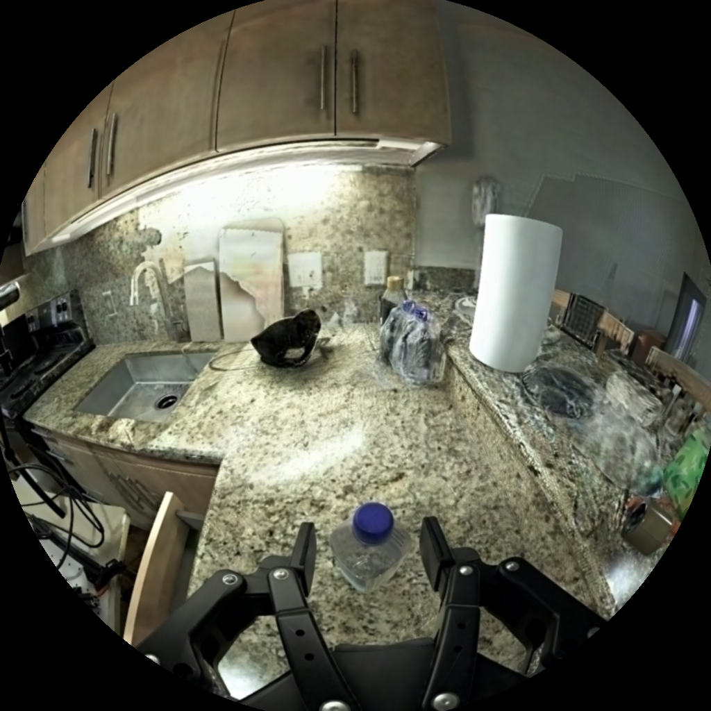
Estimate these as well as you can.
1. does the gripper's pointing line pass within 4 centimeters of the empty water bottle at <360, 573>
no
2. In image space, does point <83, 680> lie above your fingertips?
No.
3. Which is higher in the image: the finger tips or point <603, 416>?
In the image, point <603, 416> appears higher than the finger tips.
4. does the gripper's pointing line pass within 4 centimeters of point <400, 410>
no
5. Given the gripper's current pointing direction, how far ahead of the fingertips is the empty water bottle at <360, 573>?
Ignoring sideways offset, the empty water bottle at <360, 573> is ahead of the fingertips along the gripper's pointing direction by 35 millimeters.
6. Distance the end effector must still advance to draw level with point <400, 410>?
Measured along the approach axis, the fingertips are short of point <400, 410> by 409 millimeters.
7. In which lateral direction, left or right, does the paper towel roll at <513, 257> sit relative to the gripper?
With the gripper as reference, the paper towel roll at <513, 257> sits to the right.
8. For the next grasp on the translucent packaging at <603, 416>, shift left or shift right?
Horizontally, the translucent packaging at <603, 416> is offset from the gripper to the right.
